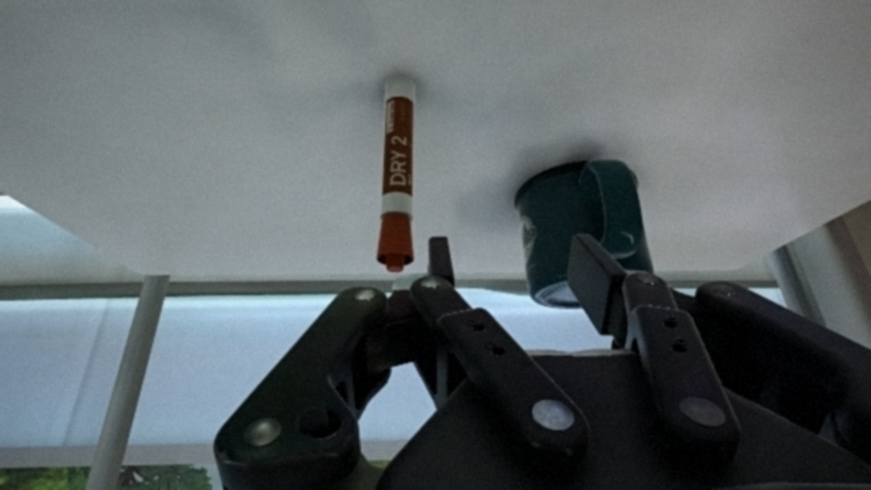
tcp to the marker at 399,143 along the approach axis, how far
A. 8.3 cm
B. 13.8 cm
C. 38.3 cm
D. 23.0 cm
A.
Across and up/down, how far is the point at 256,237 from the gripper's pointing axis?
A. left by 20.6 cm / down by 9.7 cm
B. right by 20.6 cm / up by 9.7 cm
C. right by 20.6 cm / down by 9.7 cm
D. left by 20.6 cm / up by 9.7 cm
A.
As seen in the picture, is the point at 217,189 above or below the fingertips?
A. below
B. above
B.
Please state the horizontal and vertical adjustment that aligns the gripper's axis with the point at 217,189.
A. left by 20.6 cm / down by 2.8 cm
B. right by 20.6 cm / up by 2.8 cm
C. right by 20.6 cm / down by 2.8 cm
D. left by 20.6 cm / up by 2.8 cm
A.
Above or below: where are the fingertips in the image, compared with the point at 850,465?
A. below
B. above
B.
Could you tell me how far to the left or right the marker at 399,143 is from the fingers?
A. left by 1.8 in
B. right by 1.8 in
A.
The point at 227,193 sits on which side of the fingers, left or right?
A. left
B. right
A.
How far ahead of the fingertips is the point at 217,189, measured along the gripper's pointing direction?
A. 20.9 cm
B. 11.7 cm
A.
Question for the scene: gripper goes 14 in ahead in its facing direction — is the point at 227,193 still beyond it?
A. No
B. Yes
A.
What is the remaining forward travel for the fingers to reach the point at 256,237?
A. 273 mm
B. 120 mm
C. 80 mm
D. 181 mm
A.
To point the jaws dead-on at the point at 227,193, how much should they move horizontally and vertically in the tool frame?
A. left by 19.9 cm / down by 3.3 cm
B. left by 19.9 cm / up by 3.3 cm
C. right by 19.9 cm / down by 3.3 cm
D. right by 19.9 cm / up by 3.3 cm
A.
